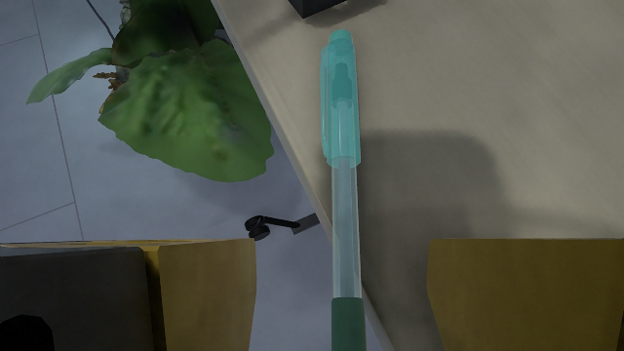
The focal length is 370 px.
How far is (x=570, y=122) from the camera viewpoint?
0.428ft

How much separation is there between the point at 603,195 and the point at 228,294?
0.405ft

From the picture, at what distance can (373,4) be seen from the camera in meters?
0.154

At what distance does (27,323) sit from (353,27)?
0.148 metres

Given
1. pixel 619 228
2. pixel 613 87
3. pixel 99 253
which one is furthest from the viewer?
pixel 613 87

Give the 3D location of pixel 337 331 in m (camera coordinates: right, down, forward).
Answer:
(0.007, 0.040, 0.094)

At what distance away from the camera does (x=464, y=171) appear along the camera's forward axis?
0.122 metres

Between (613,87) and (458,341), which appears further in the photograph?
(613,87)

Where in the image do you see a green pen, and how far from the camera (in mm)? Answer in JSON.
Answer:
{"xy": [341, 109], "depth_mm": 119}

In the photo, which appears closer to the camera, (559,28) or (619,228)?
(619,228)

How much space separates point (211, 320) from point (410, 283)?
0.074 metres

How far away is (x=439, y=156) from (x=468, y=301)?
0.066m

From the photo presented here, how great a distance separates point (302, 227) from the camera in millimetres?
857

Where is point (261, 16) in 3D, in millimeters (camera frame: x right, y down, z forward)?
(-20, -65, 151)

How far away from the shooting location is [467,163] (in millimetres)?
123

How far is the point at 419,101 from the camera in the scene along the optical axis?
134mm

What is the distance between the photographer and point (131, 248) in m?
0.029

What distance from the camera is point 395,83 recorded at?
5.39 inches
